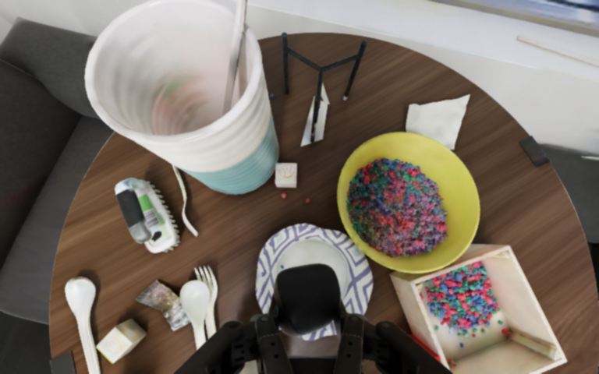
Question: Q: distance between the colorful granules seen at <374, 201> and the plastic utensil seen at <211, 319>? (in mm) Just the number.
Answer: 269

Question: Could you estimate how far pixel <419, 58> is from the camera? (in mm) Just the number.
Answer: 406

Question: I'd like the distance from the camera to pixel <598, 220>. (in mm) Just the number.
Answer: 824

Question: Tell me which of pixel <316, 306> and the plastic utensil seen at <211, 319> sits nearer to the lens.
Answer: pixel <316, 306>

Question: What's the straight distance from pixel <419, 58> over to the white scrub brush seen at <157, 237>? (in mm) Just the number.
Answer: 508

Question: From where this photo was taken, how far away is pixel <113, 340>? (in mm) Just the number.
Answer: 275

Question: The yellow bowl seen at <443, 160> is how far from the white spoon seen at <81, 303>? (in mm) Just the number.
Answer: 521

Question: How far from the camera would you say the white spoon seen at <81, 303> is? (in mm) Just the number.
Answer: 307

